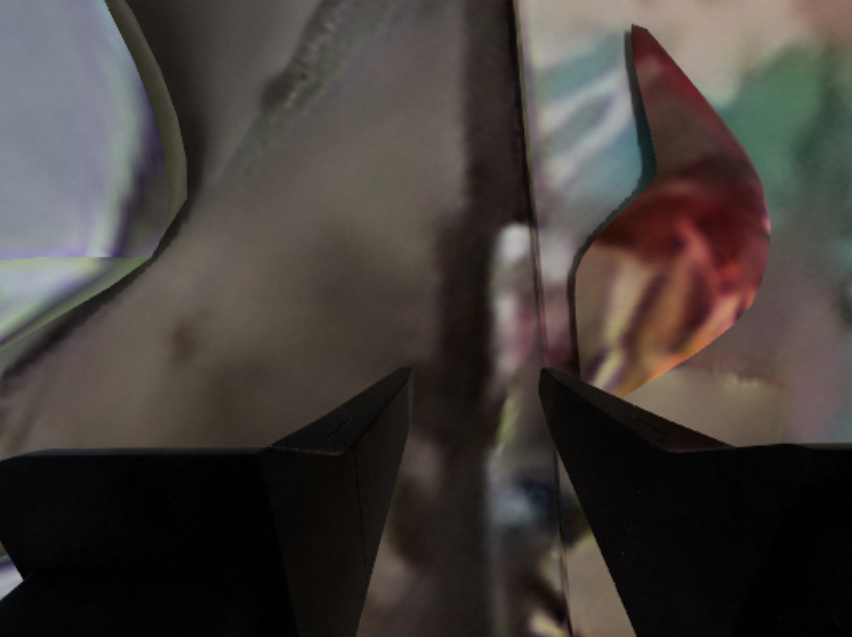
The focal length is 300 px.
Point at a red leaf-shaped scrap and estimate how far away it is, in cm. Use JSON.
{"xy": [713, 189], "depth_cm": 14.6}
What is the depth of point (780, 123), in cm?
17.7
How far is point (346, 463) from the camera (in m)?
0.051
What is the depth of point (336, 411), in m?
0.067
